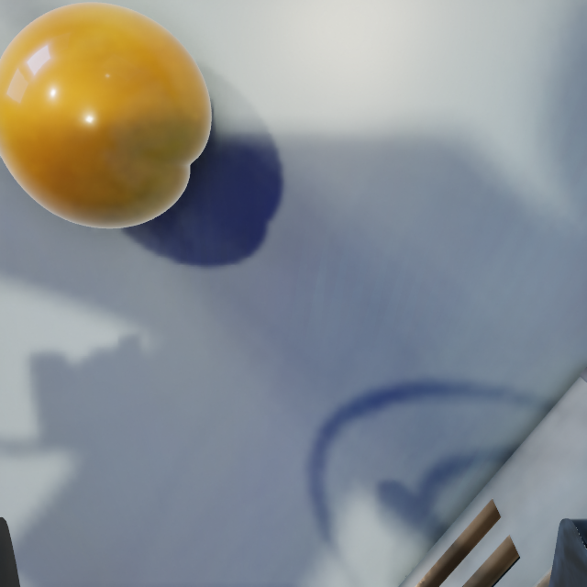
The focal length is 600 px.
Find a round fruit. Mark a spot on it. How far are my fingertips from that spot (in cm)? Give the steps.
Where the fingertips would meet: pixel (284, 506), depth ≈ 10.7 cm
Round fruit: pixel (76, 81), depth ≈ 14.2 cm
Forward = object depth - fingertip depth = 14.2 - 10.7 = 3.5 cm
Right of the fingertips ≈ -5.0 cm
Down from the fingertips ≈ -8.9 cm
Distance = sqrt(forward^2 + right^2 + down^2) = sqrt(3.5^2 + (-5.0)^2 + (-8.9)^2) = 10.8 cm
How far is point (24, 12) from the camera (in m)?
0.187
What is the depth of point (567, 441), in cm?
20.8
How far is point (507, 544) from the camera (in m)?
0.210
